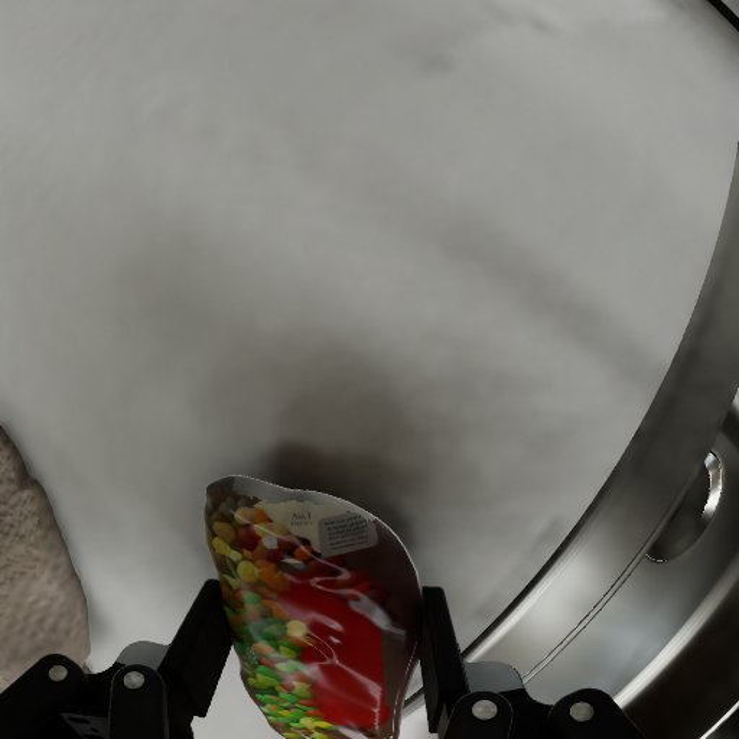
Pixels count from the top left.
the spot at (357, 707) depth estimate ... 0.086 m
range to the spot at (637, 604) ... 0.254 m
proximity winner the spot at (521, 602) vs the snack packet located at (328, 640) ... the snack packet located at (328, 640)
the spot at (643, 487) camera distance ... 0.104 m
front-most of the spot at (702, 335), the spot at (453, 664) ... the spot at (453, 664)
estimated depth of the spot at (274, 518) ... 0.080 m
